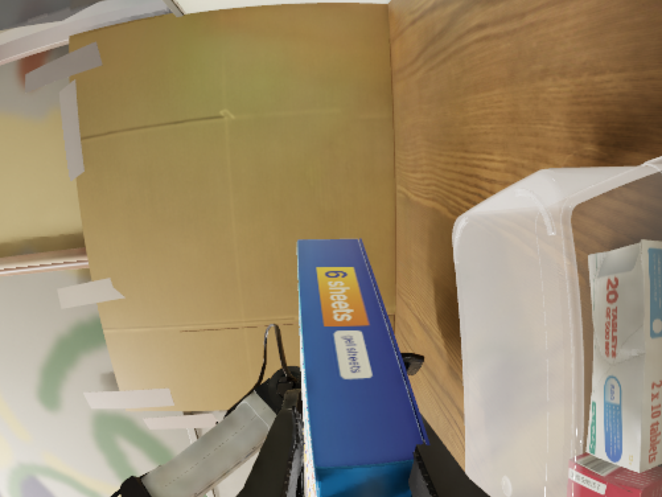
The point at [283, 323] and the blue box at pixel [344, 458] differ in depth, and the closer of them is the blue box at pixel [344, 458].
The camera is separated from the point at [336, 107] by 69.4 centimetres.
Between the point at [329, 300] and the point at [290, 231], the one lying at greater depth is the point at [290, 231].
